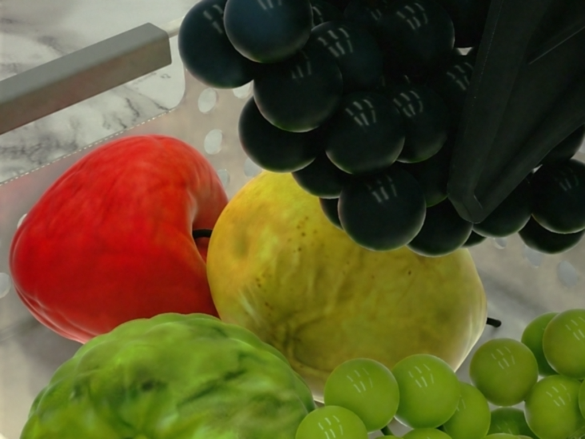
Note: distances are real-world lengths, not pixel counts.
straight-line distance pixel 1,393 to pixel 561,18	22.6 cm
closer: pixel 1,393 or pixel 176,102	Pixel 1,393
more distant of pixel 561,18 / pixel 91,318	Pixel 91,318
